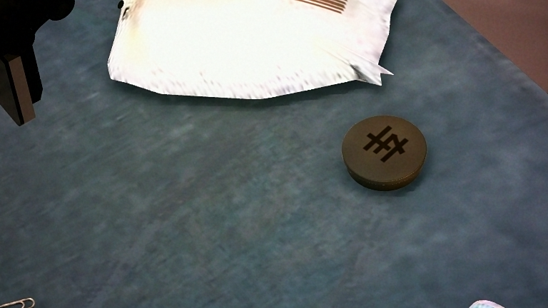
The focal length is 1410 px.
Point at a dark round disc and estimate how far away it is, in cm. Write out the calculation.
Location: (393, 153)
Opposite edges: (341, 153), (426, 153)
Span in the image = 426 − 341 = 85 px
Real span ≈ 5.2 cm
Distance from the camera = focal length × real span ÷ span in the image = 1410 × 5.2 ÷ 85 = 86.3 cm
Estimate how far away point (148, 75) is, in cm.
92.8
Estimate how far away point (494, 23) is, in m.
1.963
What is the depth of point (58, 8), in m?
0.511
